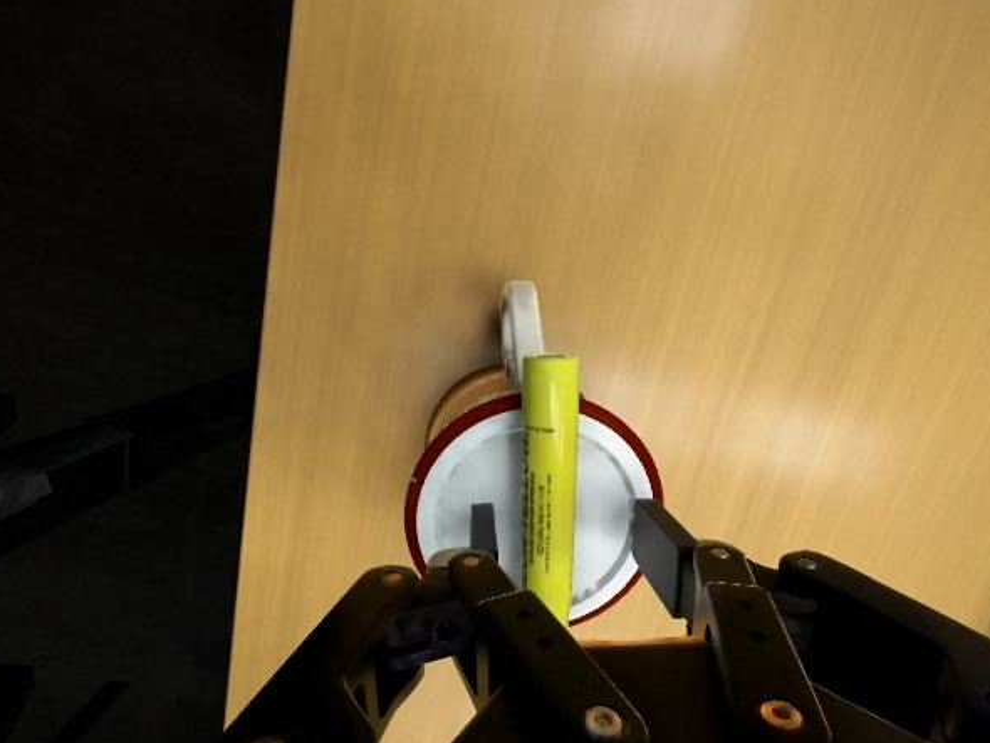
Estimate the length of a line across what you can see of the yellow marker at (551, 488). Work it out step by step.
True size ≈ 1.7 cm
Opposite edges: (522, 488), (575, 489)
Size in pixels = √((575 - 522)² + (489 - 488)²) = 53 px
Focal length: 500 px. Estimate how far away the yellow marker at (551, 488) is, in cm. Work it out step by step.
Distance from the camera = focal length · true size / size in pixels = 500 · 1.7 / 53 = 16.0 cm
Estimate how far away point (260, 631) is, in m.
0.287
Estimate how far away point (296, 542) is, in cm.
27.3
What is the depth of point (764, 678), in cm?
7.8
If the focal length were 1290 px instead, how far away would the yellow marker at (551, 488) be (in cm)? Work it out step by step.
Distance from the camera = focal length · true size / size in pixels = 1290 · 1.7 / 53 = 41.4 cm
